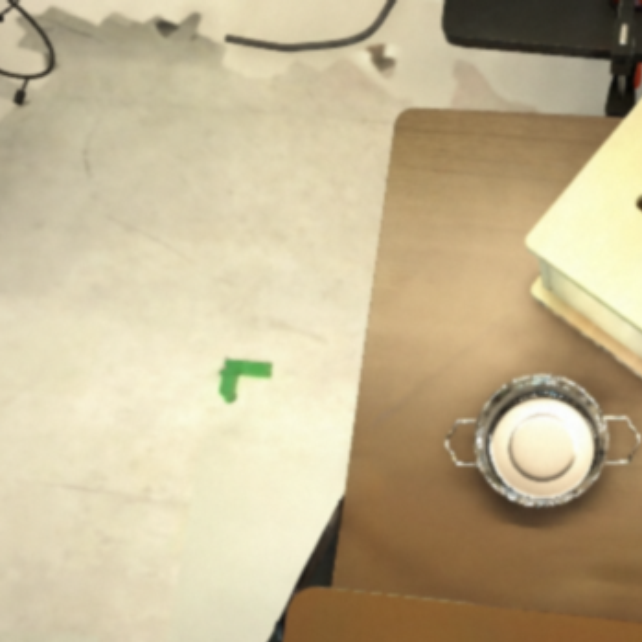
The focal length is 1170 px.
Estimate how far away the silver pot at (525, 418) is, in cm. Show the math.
Physical span ~ 10.1 cm
Opposite edges: (505, 497), (579, 385)
Span in pixels = sqrt((579 - 505)**2 + (497 - 385)**2) = 134 px
Distance from the camera = focal length * physical span / span in pixels = 1170 * 10.1 / 134 = 88.2 cm
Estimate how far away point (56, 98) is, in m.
1.875
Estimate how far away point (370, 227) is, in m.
1.751
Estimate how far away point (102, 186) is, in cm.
181.7
